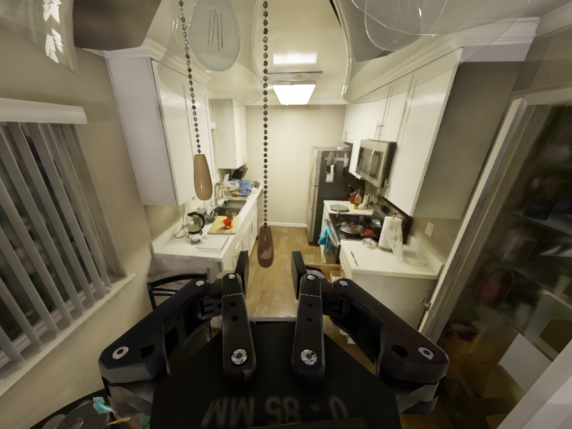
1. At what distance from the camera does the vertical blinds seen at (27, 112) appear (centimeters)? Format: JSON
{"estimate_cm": 76}
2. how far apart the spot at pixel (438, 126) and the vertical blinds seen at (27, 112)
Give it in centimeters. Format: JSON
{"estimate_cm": 210}
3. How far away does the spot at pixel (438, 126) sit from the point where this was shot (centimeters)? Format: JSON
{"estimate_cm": 132}
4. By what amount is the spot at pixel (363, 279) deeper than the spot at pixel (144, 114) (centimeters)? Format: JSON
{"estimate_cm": 45}
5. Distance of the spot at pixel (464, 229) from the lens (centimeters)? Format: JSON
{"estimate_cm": 111}
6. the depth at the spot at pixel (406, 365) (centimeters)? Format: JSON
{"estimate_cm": 8}
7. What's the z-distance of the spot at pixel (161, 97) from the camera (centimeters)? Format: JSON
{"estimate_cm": 127}
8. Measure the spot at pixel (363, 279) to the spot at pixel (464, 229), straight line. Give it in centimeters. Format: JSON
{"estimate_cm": 83}
